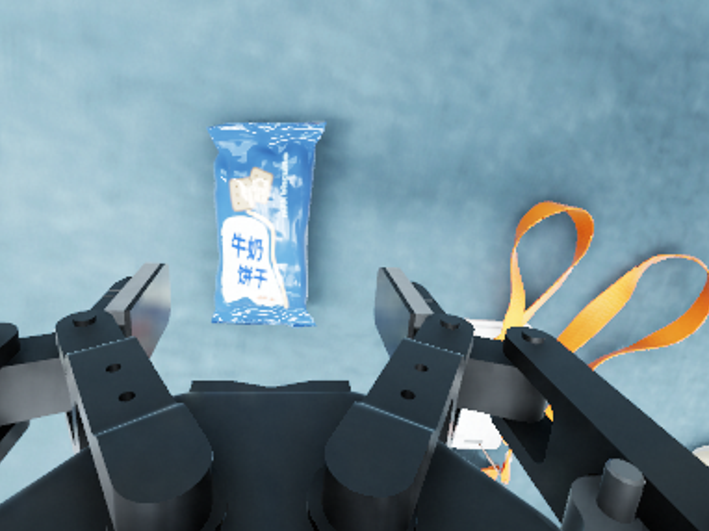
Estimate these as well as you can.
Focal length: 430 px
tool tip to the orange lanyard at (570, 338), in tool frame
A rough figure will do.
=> 7 inches right / 3 inches down / 4 inches forward
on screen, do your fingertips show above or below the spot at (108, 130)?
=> below
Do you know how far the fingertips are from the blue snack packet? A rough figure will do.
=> 3 inches
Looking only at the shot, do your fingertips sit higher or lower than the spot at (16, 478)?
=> higher
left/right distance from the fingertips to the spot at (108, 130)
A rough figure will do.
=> 3 inches left
